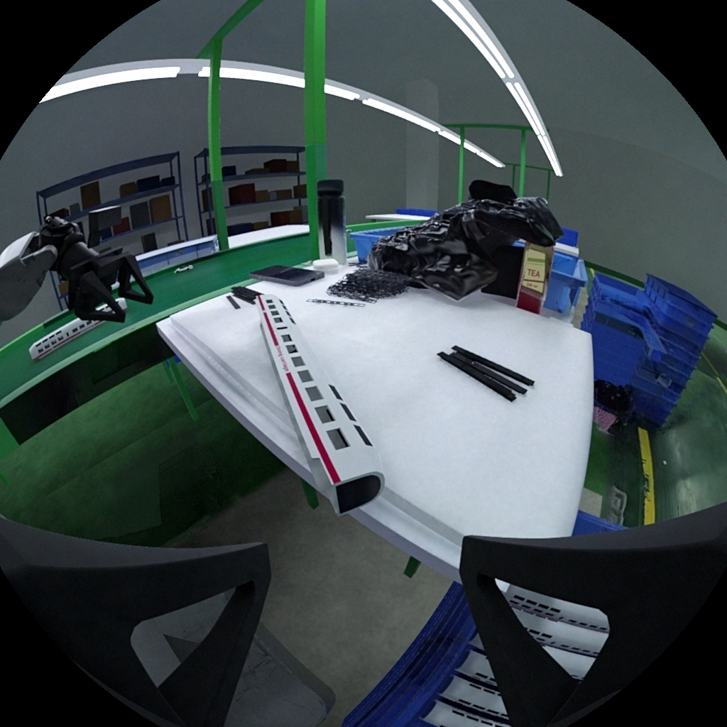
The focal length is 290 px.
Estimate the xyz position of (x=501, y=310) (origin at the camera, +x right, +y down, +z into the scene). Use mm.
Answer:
(212, -81, 401)

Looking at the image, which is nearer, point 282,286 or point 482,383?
point 482,383

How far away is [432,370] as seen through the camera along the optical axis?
0.27m

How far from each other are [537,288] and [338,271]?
390 mm

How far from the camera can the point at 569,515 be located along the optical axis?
12.9 cm

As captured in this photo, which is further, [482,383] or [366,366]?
[366,366]

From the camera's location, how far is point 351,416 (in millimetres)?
174

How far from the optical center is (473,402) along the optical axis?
0.743 ft

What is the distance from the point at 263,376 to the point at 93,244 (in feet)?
1.01

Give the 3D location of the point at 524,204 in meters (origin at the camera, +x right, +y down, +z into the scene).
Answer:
(0.250, -0.247, 0.350)

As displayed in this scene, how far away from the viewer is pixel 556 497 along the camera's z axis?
0.467 ft

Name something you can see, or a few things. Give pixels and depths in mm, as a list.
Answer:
- white train car shell [351,467]: 136 mm
- black plastic bag [463,255]: 400 mm

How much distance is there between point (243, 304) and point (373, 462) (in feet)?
1.25

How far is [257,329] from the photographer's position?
0.35m

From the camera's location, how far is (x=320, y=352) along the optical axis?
299 millimetres

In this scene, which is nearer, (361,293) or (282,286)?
(361,293)

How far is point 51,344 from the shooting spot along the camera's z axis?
15.36 inches

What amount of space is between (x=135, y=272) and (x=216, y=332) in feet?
0.50
